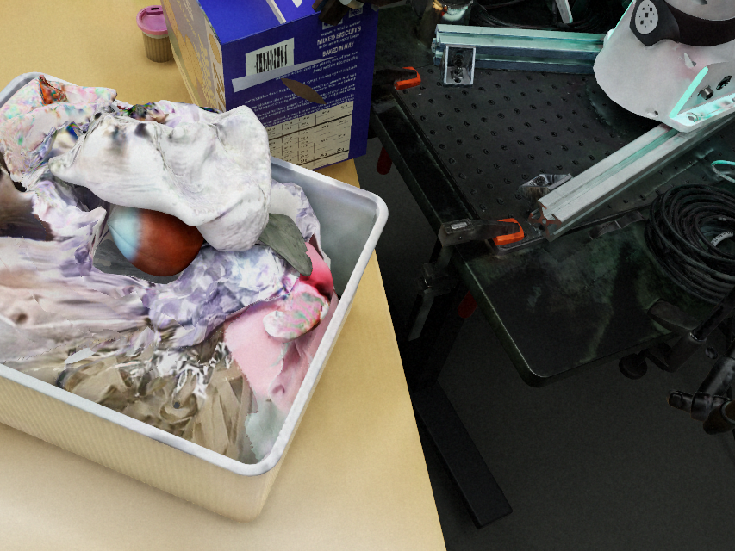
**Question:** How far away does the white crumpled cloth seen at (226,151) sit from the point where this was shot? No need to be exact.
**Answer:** 0.7 m

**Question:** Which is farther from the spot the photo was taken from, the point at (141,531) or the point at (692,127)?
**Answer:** The point at (692,127)

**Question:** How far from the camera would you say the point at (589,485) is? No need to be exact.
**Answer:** 1.6 m

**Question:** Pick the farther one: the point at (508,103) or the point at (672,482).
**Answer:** The point at (672,482)

